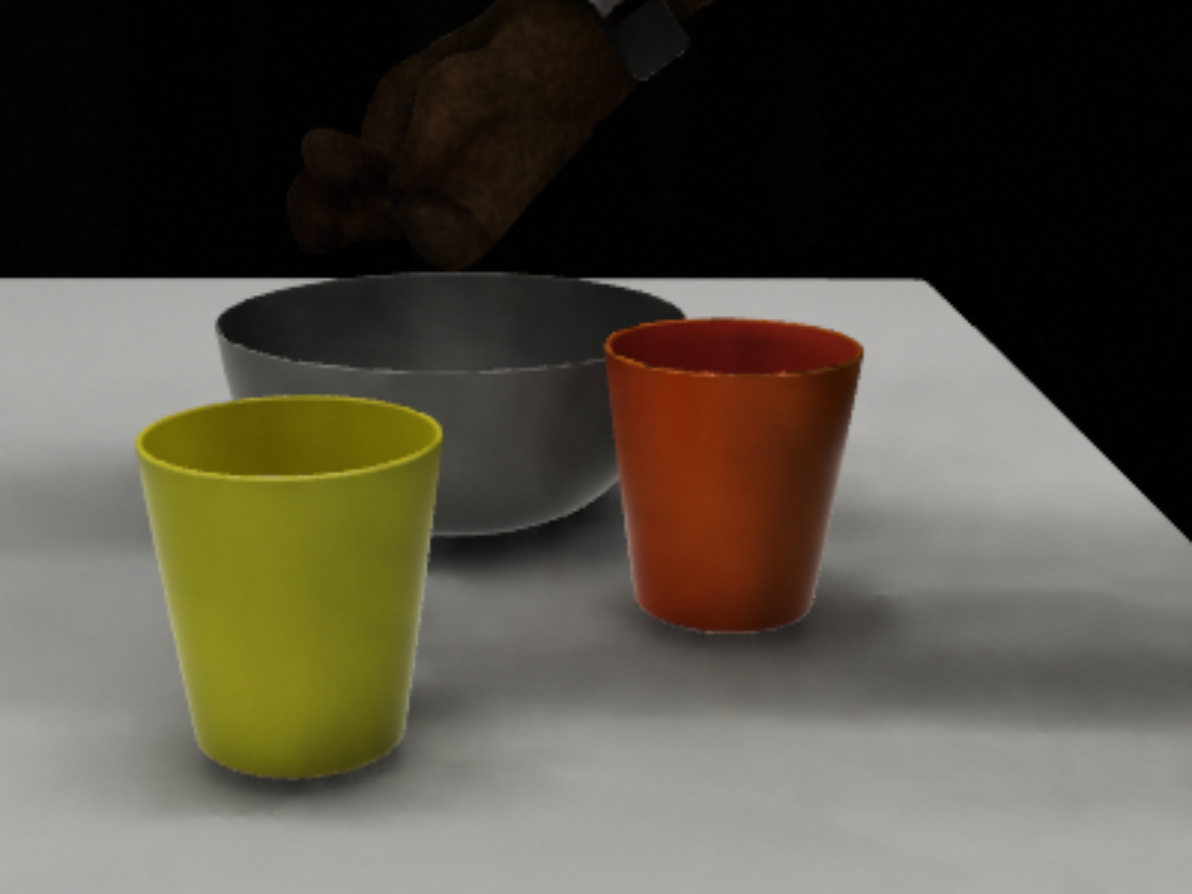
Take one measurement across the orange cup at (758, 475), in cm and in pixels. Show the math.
Actual span ~ 6.5 cm
Edge pixels: (618, 475), (838, 475)
Apparent span = 838 - 618 = 220 px
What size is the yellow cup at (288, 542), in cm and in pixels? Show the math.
Actual span ~ 10.5 cm
Edge pixels: (288, 394), (288, 776)
Apparent span = 776 - 394 = 382 px
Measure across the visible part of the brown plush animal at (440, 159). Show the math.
Actual span ~ 12.6 cm
Edge pixels: (318, 253), (606, 33)
Apparent span = sqrt((606 - 318)**2 + (253 - 33)**2) = 362 px
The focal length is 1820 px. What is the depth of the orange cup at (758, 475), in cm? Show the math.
Depth = focal length * actual span / apparent span = 1820 * 6.5 / 220 = 53.8 cm
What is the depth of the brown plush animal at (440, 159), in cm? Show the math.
Depth = focal length * actual span / apparent span = 1820 * 12.6 / 362 = 63.3 cm
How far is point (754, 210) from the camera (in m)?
1.287
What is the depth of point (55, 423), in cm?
79.3
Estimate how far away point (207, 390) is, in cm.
84.6
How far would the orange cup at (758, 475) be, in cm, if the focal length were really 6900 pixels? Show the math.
Depth = focal length * actual span / apparent span = 6900 * 6.5 / 220 = 203.9 cm
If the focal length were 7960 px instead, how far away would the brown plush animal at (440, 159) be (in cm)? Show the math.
Depth = focal length * actual span / apparent span = 7960 * 12.6 / 362 = 277.1 cm
